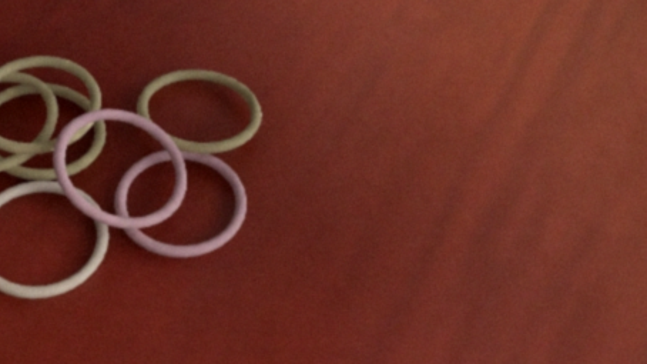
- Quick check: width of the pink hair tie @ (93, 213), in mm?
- 21 mm
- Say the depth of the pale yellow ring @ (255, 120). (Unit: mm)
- 170 mm
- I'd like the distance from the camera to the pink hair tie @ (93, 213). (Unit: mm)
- 151 mm
